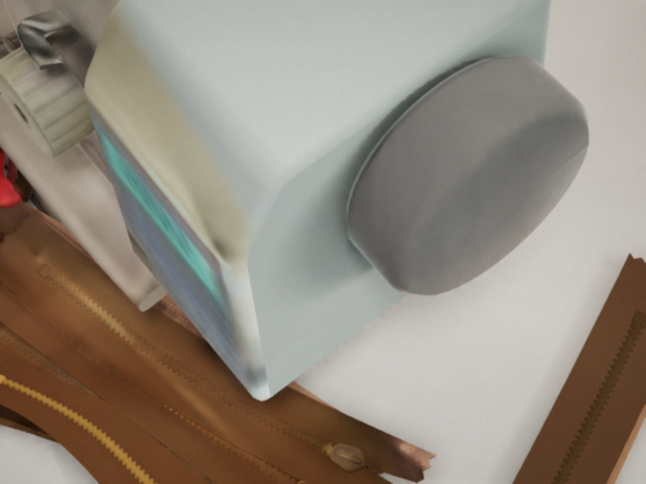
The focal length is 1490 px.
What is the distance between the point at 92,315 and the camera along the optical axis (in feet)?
1.986

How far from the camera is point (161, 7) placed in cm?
43.5

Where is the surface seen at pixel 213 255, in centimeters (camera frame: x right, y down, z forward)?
(-3.2, 0.4, 43.7)

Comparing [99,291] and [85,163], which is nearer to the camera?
[85,163]

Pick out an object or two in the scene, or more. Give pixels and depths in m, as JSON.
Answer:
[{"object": "brown zipper", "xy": [90, 373], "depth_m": 0.594}, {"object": "grey sewing machine handwheel", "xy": [532, 134], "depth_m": 0.415}]

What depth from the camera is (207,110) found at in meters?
0.420

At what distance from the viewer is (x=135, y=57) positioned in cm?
43.6

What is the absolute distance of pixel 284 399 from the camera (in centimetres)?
58.2

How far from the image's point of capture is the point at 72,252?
62.0 cm

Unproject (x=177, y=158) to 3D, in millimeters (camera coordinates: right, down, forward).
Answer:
(-42, -24, 431)

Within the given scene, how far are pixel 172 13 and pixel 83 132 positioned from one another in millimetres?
88

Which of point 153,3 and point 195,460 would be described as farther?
point 195,460

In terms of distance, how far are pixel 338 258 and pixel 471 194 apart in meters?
0.066

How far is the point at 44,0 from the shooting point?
1.707 feet

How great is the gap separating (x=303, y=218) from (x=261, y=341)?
60mm

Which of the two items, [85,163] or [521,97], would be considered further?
[85,163]

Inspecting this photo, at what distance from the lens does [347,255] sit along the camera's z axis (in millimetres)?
472

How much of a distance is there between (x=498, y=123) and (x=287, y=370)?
0.453ft
